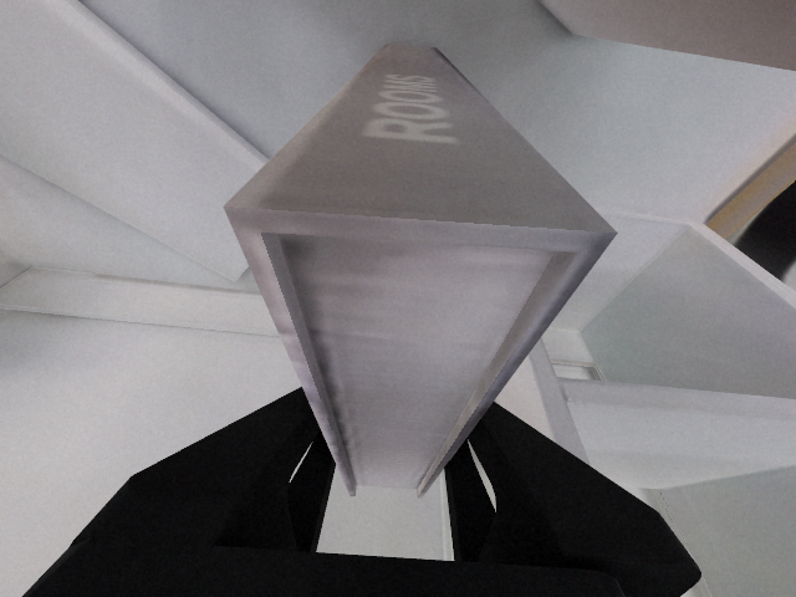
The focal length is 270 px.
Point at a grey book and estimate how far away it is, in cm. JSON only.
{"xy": [377, 244], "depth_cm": 3.2}
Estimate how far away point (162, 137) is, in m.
0.28
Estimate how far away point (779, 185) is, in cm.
38.1
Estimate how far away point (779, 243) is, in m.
0.50
